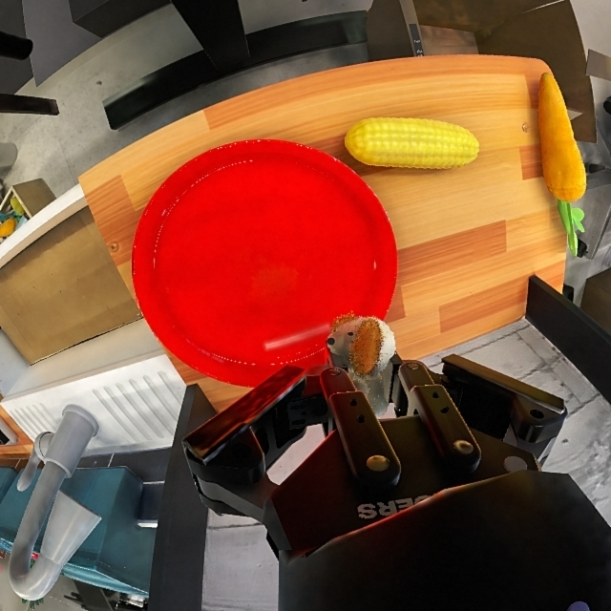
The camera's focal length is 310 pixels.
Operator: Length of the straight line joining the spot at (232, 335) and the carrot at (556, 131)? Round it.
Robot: Around 31 centimetres, point to point.
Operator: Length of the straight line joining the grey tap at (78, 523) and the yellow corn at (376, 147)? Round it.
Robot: Around 31 centimetres, point to point.
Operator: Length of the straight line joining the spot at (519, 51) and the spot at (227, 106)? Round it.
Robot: Around 77 centimetres, point to point.
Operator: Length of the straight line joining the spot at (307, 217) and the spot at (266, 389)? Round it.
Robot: Around 13 centimetres, point to point.
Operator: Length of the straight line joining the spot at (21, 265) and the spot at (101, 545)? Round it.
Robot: Around 33 centimetres, point to point.
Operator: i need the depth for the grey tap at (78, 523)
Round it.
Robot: It's 13 centimetres away.
